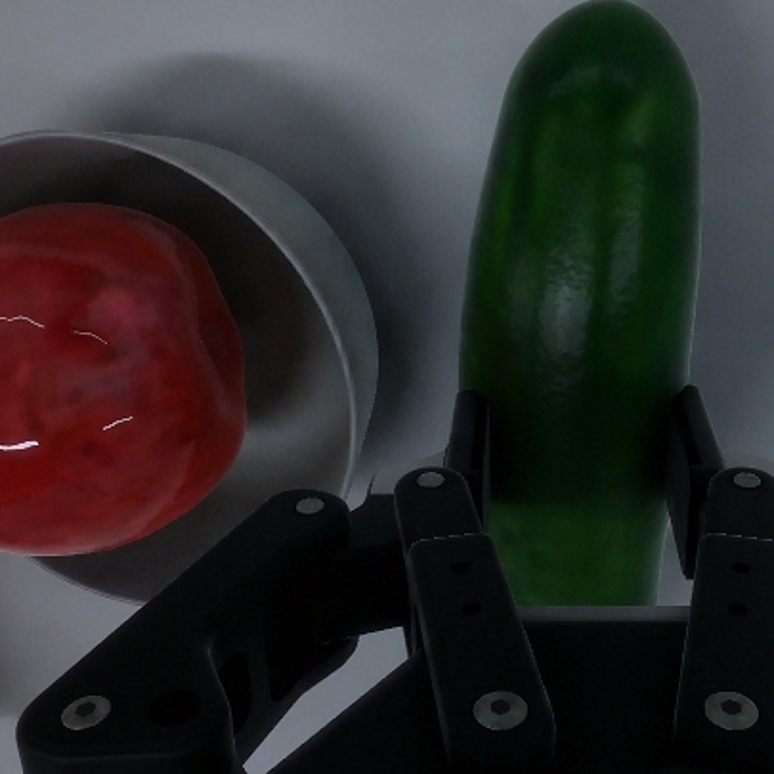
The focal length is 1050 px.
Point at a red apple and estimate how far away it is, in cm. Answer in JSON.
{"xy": [67, 413], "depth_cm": 21.1}
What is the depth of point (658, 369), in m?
0.196
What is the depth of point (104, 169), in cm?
26.7
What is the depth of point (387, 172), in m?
0.260
